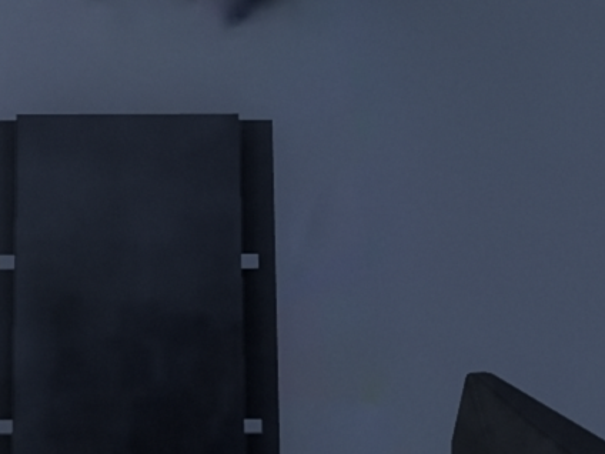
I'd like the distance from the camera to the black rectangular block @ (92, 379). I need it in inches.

About 7.1 inches.

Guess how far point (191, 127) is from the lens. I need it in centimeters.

About 18.7 centimeters.

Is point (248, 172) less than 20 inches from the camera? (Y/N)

Y

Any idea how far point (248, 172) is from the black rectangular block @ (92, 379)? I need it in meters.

~0.059 meters

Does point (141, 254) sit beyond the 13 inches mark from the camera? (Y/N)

N

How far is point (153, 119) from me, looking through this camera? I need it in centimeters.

18.5 centimeters, roughly.

